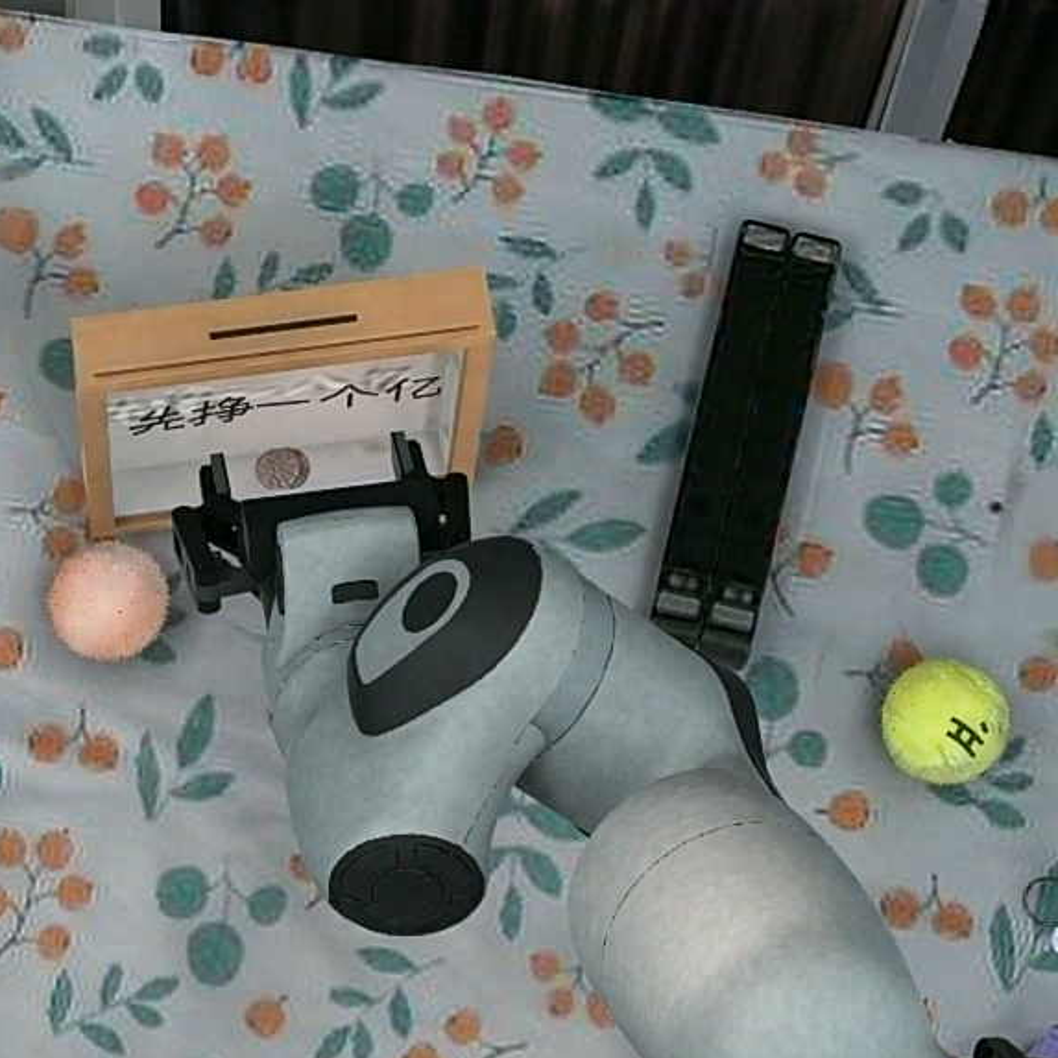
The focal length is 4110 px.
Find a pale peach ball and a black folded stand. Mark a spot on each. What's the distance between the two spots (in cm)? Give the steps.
Pale peach ball: pixel (102, 619), depth ≈ 225.6 cm
Black folded stand: pixel (737, 482), depth ≈ 232.5 cm
Difference in the image plane ≈ 36.3 cm
Depth difference = 232.5 − 225.6 = 6.9 cm
Straight-line distance = √(difference in the image plane² + depth difference²) = √(36.3² + 6.9²) = 36.9 cm
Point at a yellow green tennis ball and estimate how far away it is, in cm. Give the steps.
Pixel: (933, 698)
Edges: (888, 692), (1002, 749)
Size in pixels = √((1002 − 888)² + (749 − 692)²) = 127 px
Real size ≈ 6.9 cm
Depth = focal length × real size / size in pixels = 4110 × 6.9 / 127 = 223.3 cm
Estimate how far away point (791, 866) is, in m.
1.57
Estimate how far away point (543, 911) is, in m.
2.26
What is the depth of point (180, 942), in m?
2.25
